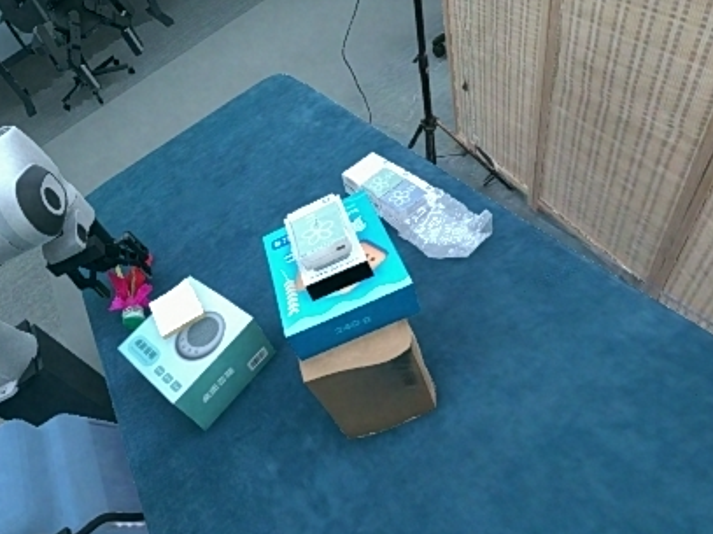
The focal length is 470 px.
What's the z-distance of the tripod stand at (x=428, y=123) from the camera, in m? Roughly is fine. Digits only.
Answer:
1.55
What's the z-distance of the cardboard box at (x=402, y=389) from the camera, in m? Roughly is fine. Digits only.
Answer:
0.53
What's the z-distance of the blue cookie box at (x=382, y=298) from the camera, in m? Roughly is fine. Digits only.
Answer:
0.47
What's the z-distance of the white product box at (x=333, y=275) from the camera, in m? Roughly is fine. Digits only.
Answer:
0.47
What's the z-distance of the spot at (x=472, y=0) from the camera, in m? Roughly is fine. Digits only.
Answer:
1.60
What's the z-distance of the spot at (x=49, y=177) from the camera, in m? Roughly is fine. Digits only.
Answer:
0.60
